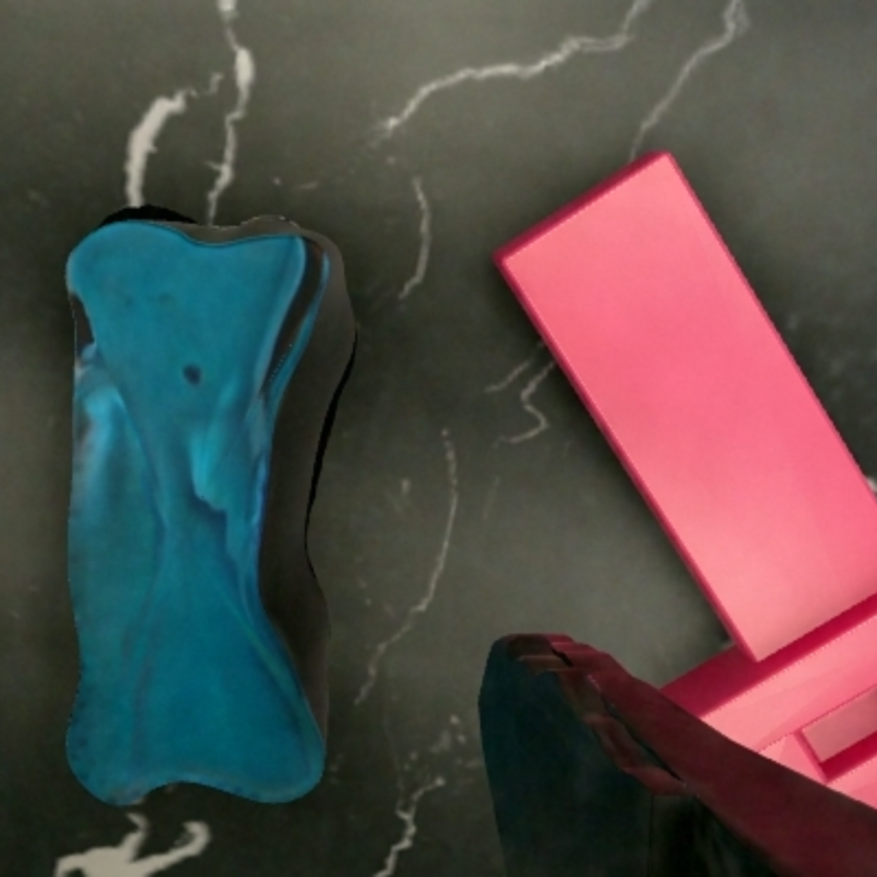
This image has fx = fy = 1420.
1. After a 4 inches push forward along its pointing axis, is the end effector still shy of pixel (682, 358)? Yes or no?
no
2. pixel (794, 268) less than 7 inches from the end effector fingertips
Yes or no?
yes
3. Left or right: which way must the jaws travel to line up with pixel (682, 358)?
right
